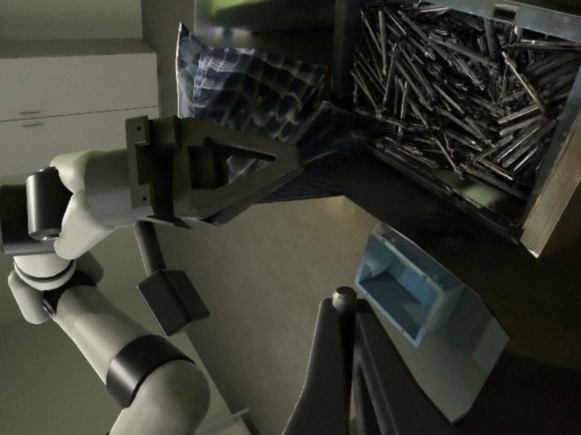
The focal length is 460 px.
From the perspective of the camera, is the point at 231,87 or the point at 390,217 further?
the point at 231,87

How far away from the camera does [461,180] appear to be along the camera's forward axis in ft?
1.56

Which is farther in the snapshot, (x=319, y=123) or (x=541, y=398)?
(x=319, y=123)

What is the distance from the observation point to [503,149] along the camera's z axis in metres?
0.46

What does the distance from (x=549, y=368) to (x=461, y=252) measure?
0.421 ft

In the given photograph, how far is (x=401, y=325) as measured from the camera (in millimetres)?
1768

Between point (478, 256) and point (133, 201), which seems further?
point (478, 256)

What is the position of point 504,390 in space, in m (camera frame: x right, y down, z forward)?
(0.144, 0.117, 0.311)

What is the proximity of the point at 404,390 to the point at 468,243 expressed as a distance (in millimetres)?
380

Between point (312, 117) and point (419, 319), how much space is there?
1.44 m

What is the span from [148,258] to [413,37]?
0.35m

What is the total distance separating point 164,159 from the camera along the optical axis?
330 mm

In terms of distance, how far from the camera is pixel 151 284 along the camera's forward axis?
1.009 ft

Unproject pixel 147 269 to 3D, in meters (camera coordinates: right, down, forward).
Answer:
(-0.101, 0.037, 0.325)

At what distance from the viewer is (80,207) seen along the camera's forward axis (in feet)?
1.06

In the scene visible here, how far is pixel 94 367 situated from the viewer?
21.99 inches

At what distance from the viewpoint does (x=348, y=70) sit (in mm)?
562
